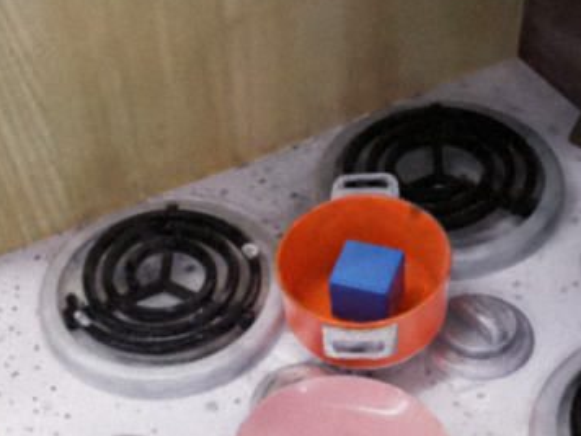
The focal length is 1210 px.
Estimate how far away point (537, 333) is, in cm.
60.0
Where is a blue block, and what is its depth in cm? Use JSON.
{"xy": [379, 280], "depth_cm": 59.0}
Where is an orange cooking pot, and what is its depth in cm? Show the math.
Position in the image: (310, 293)
Edge pixels: (300, 343), (429, 214)
Size in pixels = sqrt((429 - 300)**2 + (343 - 214)**2) = 182 px
Physical size ~ 9.0 cm
Distance from the camera = focal length * physical size / size in pixels = 1210 * 9.0 / 182 = 59.8 cm
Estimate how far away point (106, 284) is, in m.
0.635
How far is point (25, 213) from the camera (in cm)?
67.2
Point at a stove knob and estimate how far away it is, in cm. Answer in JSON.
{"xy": [483, 320], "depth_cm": 58.4}
